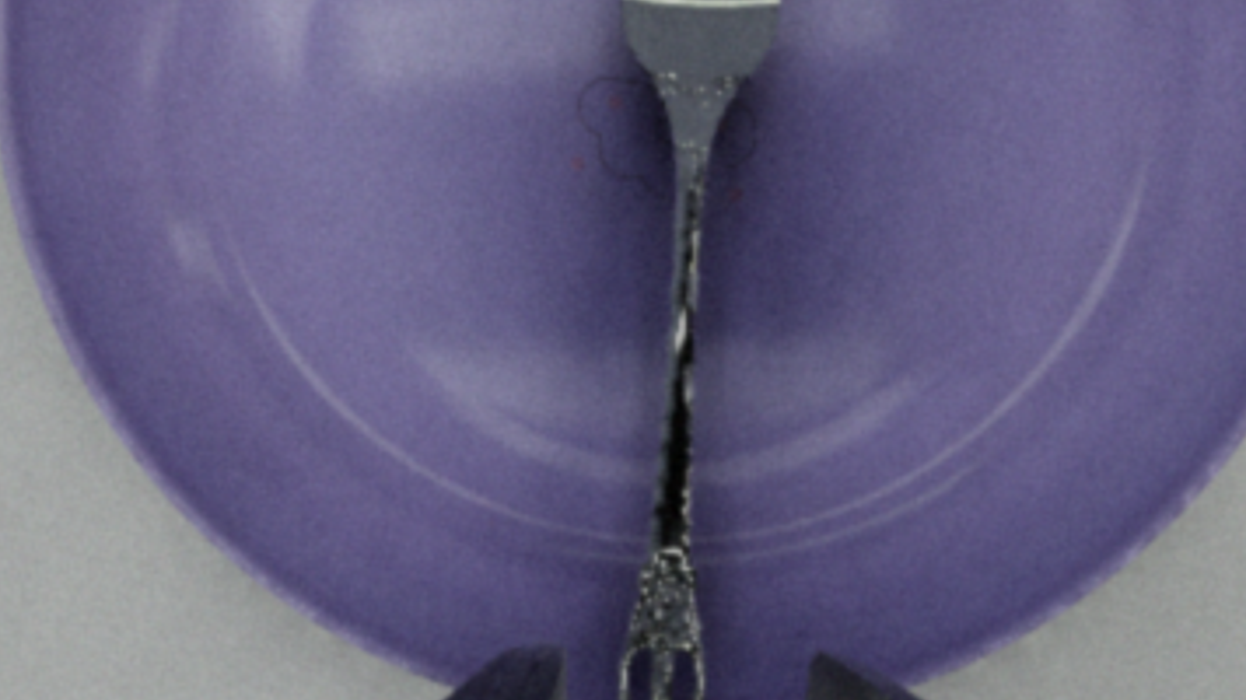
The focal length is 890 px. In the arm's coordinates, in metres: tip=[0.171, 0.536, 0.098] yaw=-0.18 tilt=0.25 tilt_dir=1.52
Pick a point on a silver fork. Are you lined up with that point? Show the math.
Silver fork: at (663, 29)
Spot straight below the gripper: (677, 515)
Offset right in the image ≈ -0.003 m
Offset up in the image ≈ 0.077 m
Image right, in the arm's axes = (cos(yaw), sin(yaw)) = (cos(-0.18), sin(-0.18)) = (0.984, -0.179)
Image up, in the arm's axes = (-sin(yaw), cos(yaw)) = (0.179, 0.984)
Move = offset right × image right + offset up × image up = -0.003 × (0.984, -0.179) + 0.077 × (0.179, 0.984) = (0.011, 0.076) m
Goal = tip + move = (0.171, 0.536) + (0.011, 0.076) = (0.182, 0.612) m
Distance to move = √(0.011² + 0.076²) = 0.077 m
Lined up (within 0.02 m)? 0.077 ≥ 0.02, so no
